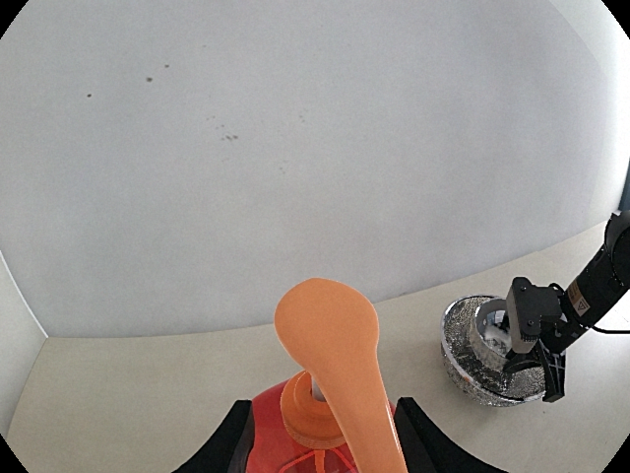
Operator: Tell me how far it is between the silver mesh strainer bowl at pixel (461, 384) and point (401, 407).
Robot: 24.9 cm
Operator: Is the distance from the camera to the silver mesh strainer bowl at pixel (461, 384) greater than the distance to point (261, 313)?
Robot: no
Operator: am i right that point (401, 354) is further from camera than point (190, 401)
Robot: yes
Operator: Need to know the nearer one: point (401, 407) or point (177, 363).
Robot: point (401, 407)
Operator: Is point (397, 80) less than 10 cm from the camera?
Robot: no
Operator: How far is point (503, 61) from me, looking through this camera?
Robot: 31.8 cm
Operator: Find the real distance, not the image one, between point (190, 401) and point (503, 61).
Robot: 79.1 cm
